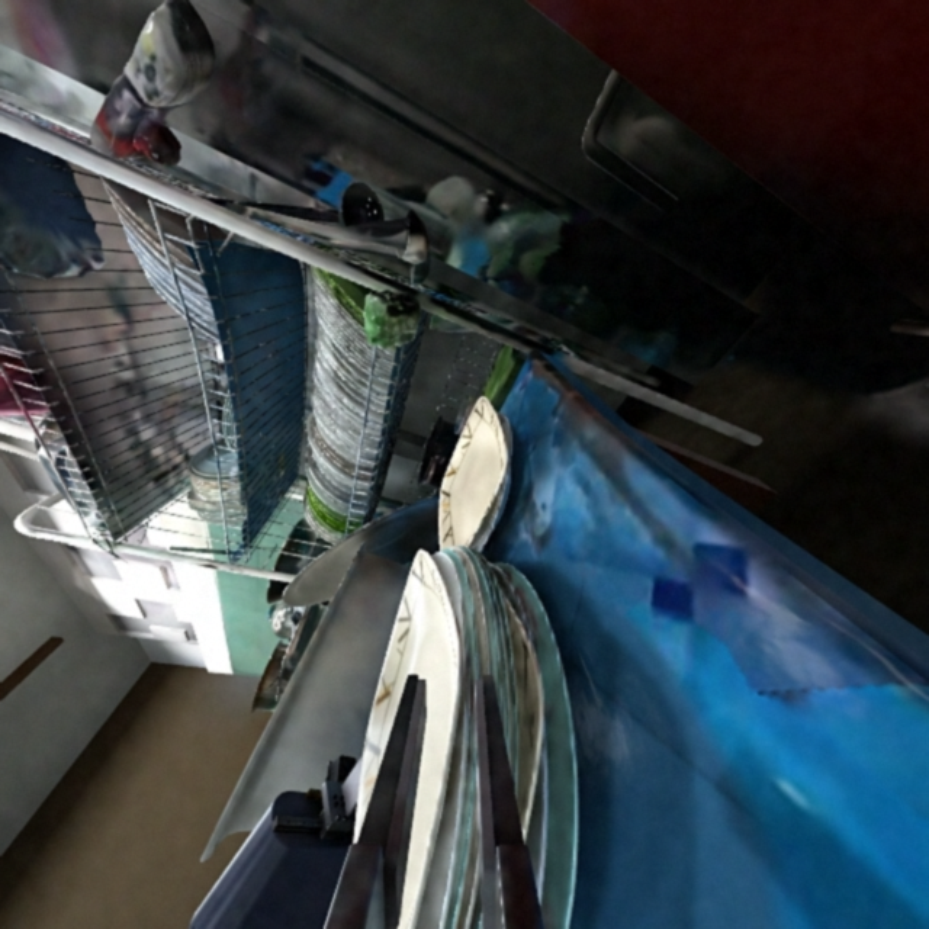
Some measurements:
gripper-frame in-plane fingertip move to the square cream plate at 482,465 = right by 3.2 cm; up by 6.0 cm
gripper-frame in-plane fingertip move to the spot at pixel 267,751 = left by 22.8 cm; down by 27.0 cm
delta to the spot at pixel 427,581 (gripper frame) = left by 3.1 cm; down by 3.8 cm; forward by 15.8 cm
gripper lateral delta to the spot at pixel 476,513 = right by 2.2 cm
